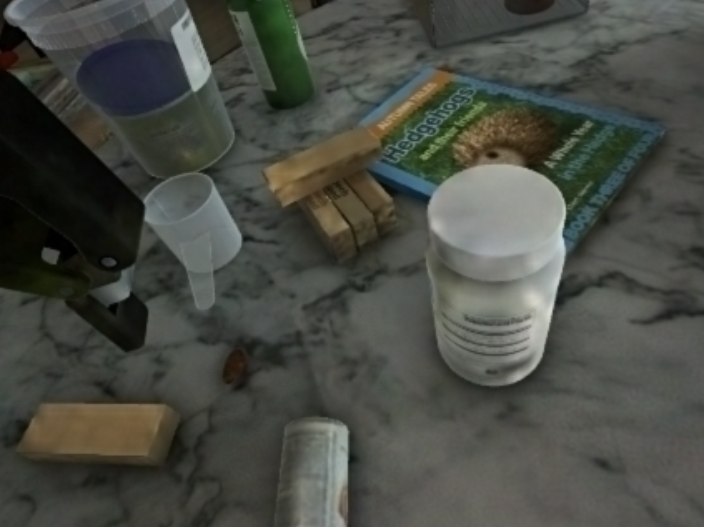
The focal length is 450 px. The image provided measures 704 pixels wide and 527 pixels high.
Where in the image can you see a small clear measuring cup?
(187, 233)

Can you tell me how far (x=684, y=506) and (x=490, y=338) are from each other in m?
0.097

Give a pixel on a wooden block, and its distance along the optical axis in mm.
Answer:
(107, 434), 225 mm

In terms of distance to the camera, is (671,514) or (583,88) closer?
(671,514)

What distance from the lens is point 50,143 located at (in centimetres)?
12.4

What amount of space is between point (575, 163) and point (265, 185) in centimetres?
22.0

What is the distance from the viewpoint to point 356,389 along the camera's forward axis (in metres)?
0.228

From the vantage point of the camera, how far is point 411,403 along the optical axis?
218 millimetres

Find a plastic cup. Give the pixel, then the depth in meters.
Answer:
(143, 37), 0.295 meters

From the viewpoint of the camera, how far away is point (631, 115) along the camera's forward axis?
1.025ft

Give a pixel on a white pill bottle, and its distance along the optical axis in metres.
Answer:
(503, 313), 0.162 metres

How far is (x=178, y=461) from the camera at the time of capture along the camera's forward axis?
0.225 meters

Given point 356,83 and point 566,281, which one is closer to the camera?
point 566,281

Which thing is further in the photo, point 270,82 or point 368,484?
point 270,82

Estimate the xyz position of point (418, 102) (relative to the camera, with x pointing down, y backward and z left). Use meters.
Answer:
(-0.131, -0.363, -0.055)

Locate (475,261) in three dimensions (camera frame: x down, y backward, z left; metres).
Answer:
(-0.001, -0.147, -0.041)

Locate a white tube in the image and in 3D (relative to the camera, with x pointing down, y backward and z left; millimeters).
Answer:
[325,467], at (82, -181, 10)

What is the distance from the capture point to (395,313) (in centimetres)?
25.2

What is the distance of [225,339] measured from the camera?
0.266 m

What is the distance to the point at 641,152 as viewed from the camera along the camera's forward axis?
27.7 cm

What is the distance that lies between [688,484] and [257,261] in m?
0.248

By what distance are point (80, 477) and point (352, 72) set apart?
382mm
